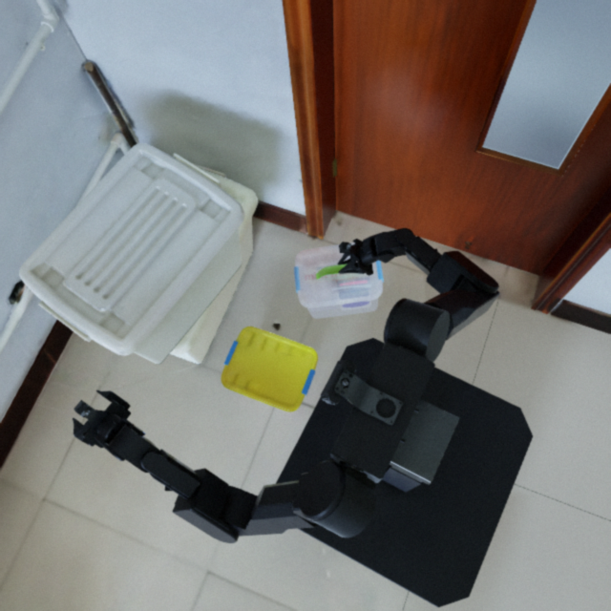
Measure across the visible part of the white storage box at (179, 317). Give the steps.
Real size ≈ 40.8 cm
Edges: (146, 358), (240, 246)
Size in the image = sqrt((240 - 146)^2 + (358 - 246)^2) = 146 px
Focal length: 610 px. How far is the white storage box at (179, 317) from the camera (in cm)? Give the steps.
Distance = focal length * real size / size in the image = 610 * 40.8 / 146 = 170.5 cm
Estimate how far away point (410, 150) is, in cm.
181.4
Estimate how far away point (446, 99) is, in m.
1.563
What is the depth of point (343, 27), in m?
1.472
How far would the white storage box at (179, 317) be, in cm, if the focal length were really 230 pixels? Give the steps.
Distance = focal length * real size / size in the image = 230 * 40.8 / 146 = 64.3 cm
